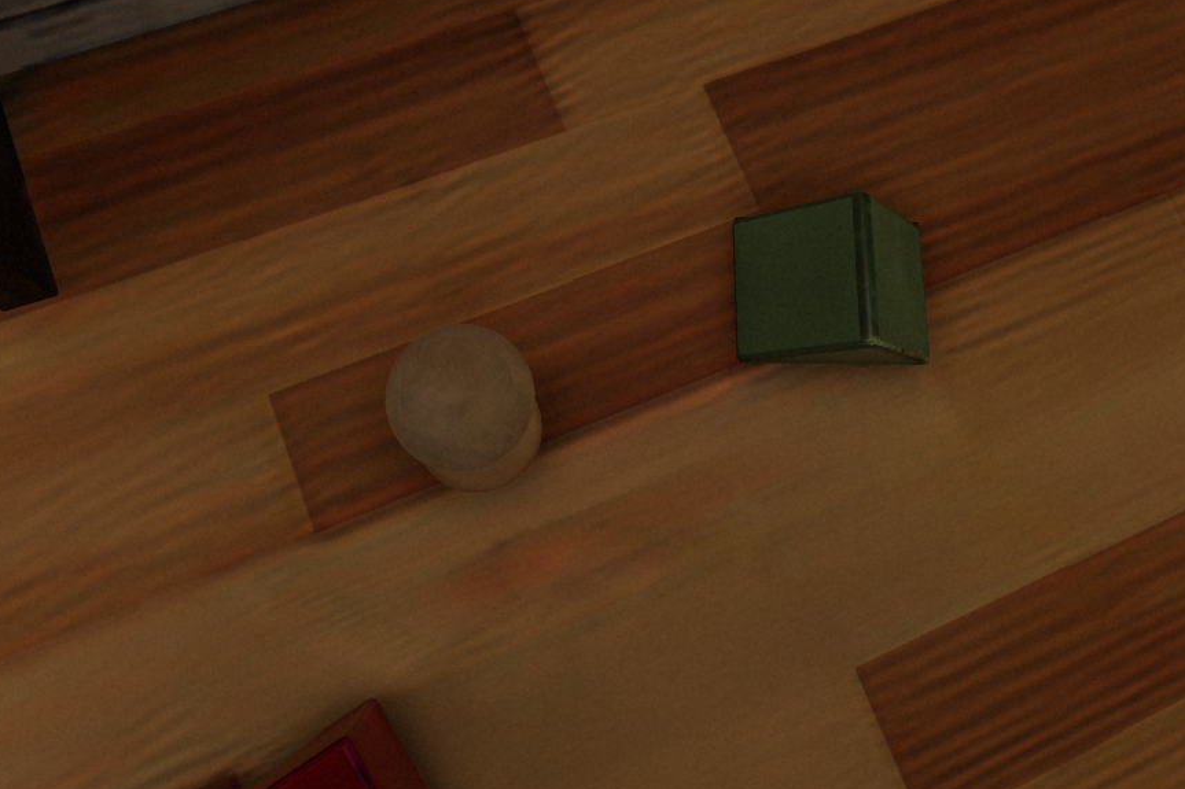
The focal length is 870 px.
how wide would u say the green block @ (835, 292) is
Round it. around 4 cm
